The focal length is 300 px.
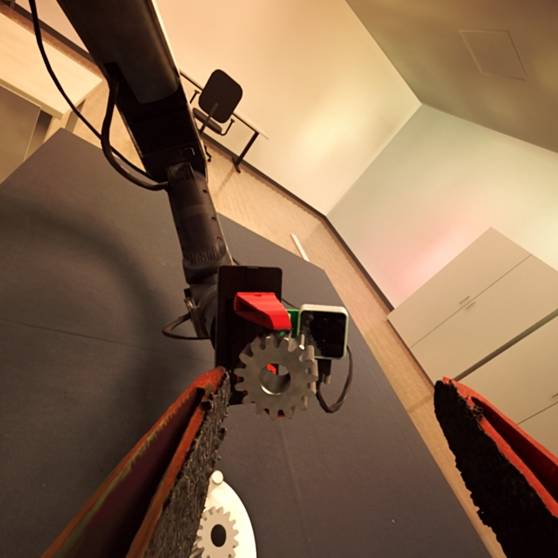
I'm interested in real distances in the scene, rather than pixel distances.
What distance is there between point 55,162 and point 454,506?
1.018 m

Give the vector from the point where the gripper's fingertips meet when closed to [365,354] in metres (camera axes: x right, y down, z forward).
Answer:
(0.229, 0.174, 0.756)

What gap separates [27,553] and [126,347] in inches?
8.00

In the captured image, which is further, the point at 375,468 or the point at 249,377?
the point at 375,468

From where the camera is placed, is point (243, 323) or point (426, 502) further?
point (426, 502)

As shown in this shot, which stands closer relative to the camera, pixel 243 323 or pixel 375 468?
pixel 243 323

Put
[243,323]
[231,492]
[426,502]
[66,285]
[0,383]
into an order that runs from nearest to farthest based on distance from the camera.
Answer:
[243,323], [0,383], [231,492], [66,285], [426,502]

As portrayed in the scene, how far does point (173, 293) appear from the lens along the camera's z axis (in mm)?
519

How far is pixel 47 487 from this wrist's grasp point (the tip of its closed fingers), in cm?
29.3

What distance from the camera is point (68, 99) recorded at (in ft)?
1.281

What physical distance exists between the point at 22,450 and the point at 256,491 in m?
0.243

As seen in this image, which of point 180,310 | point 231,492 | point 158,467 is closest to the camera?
point 158,467

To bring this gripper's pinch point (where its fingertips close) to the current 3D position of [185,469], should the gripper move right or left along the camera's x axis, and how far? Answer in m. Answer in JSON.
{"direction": "left", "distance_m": 0.033}

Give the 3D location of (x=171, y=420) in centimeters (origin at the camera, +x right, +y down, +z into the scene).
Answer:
(-2.6, 3.4, 7.1)

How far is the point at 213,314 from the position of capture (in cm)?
25.0

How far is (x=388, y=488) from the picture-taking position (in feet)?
1.665

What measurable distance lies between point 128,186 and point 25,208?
0.260m

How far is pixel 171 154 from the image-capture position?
0.405 meters

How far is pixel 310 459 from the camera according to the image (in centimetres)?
44.6

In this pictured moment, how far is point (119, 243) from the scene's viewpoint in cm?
52.4

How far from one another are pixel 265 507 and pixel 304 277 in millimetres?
687

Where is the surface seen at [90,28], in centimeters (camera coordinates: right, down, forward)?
(-17.1, -22.7, 27.4)

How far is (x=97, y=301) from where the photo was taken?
0.410 m

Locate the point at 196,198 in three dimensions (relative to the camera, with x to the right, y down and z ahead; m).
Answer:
(-0.113, -0.110, 0.411)

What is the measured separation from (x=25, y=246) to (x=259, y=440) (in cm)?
40.7

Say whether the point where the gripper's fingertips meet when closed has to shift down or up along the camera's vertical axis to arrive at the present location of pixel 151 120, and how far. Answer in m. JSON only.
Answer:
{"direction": "up", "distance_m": 0.235}

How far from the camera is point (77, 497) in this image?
25.6 cm
